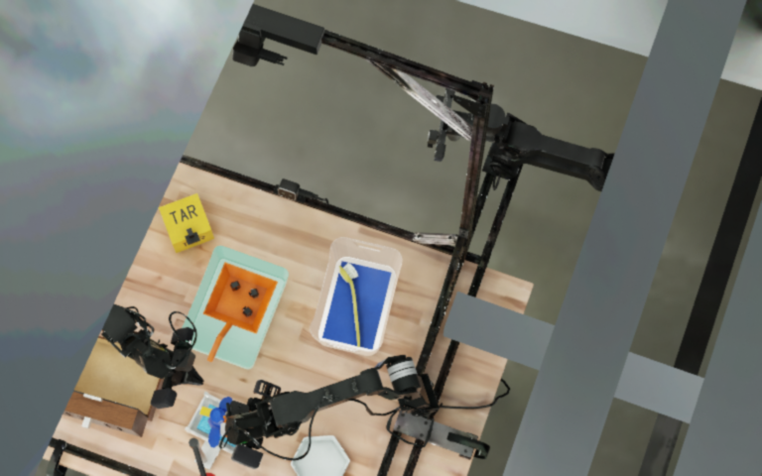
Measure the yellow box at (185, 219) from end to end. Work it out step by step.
Actual size: about 11.7 cm
Edge pixels: (178, 200), (195, 245)
Size in the image = sqrt((195 - 178)^2 + (245 - 200)^2) = 48 px
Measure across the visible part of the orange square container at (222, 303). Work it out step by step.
Actual size: about 13.2 cm
Edge pixels: (206, 306), (258, 327)
Size in the image = sqrt((258 - 206)^2 + (327 - 306)^2) = 56 px
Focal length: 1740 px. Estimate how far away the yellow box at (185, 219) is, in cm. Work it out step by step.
Depth = focal length * actual size / size in the image = 1740 * 11.7 / 48 = 424.1 cm
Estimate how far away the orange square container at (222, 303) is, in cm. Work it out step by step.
Depth = focal length * actual size / size in the image = 1740 * 13.2 / 56 = 410.1 cm
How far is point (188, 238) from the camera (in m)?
4.021
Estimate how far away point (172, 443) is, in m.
3.964
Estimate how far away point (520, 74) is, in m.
5.108
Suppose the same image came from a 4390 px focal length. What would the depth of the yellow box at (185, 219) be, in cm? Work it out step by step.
Depth = focal length * actual size / size in the image = 4390 * 11.7 / 48 = 1070.1 cm
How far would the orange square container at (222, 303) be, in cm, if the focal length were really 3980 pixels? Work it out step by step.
Depth = focal length * actual size / size in the image = 3980 * 13.2 / 56 = 938.1 cm
